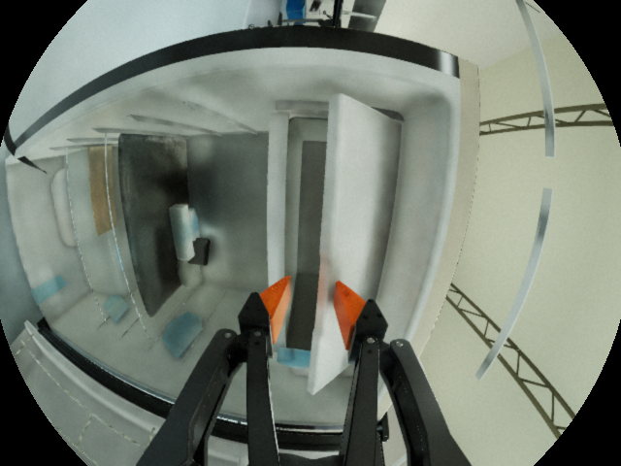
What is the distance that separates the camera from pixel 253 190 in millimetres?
489

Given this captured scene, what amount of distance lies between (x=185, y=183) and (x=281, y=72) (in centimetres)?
44.0

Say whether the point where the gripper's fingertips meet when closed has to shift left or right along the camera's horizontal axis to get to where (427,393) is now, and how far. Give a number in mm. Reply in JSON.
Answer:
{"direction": "right", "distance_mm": 55}

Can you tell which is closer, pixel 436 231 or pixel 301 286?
pixel 436 231

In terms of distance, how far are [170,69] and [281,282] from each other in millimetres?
192

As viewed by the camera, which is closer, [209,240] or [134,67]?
[134,67]

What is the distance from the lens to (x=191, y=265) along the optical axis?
50.8 cm

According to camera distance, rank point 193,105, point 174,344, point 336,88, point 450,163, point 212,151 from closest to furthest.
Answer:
point 450,163 → point 336,88 → point 193,105 → point 174,344 → point 212,151

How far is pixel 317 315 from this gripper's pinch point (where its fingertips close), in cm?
2.5

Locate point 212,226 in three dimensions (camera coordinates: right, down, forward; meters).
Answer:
(-0.246, -0.016, 0.518)

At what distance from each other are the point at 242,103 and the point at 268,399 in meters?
0.253

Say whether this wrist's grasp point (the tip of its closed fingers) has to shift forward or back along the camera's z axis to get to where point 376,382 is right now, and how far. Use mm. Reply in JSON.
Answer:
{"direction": "back", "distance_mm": 103}

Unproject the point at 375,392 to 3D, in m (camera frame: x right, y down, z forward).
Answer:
(0.030, 0.074, 0.082)

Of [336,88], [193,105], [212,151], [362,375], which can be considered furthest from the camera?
[212,151]

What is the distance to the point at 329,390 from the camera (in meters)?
0.293

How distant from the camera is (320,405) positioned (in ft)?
0.872

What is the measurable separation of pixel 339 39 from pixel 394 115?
0.375 feet

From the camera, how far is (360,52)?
10.7 centimetres

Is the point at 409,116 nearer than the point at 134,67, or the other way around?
the point at 134,67

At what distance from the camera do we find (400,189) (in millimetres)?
218

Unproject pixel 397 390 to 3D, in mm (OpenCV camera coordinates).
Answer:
(49, 89, 97)

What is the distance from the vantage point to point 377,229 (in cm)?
21.6

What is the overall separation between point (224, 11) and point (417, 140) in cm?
182.1

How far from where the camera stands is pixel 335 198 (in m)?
0.153

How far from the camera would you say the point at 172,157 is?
0.392 metres

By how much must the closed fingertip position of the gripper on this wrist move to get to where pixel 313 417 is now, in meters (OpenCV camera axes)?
(0.003, 0.218, 0.053)

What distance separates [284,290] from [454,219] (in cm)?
14.1
